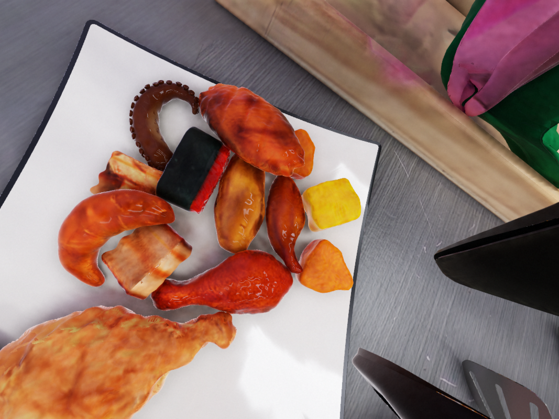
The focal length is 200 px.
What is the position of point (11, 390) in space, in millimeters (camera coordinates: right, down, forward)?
(-94, 63, 58)

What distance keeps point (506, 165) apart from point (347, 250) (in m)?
0.182

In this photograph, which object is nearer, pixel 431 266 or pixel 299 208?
pixel 299 208

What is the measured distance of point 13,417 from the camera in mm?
56

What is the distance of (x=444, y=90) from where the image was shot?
9.29 inches

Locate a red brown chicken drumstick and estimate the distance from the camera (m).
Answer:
(263, 288), 0.109 m

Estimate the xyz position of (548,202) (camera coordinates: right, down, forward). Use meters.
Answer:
(0.251, -0.007, 0.219)

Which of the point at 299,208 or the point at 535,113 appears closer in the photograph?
the point at 299,208

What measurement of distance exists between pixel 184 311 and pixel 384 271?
0.522 ft

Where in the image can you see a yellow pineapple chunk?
(317,200)

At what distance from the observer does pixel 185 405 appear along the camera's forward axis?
0.336ft

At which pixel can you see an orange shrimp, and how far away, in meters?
(101,224), 0.087 meters

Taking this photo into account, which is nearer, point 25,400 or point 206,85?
point 25,400

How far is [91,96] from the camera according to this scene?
0.109 m

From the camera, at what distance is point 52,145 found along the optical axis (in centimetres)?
9.9

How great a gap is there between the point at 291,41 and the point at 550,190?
0.912 ft

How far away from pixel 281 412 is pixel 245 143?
6.10 inches

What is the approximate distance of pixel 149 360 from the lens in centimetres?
7.9

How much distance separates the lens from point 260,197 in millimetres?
126

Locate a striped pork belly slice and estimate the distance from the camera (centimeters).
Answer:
(158,260), 9.1 centimeters

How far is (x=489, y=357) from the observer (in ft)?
0.645
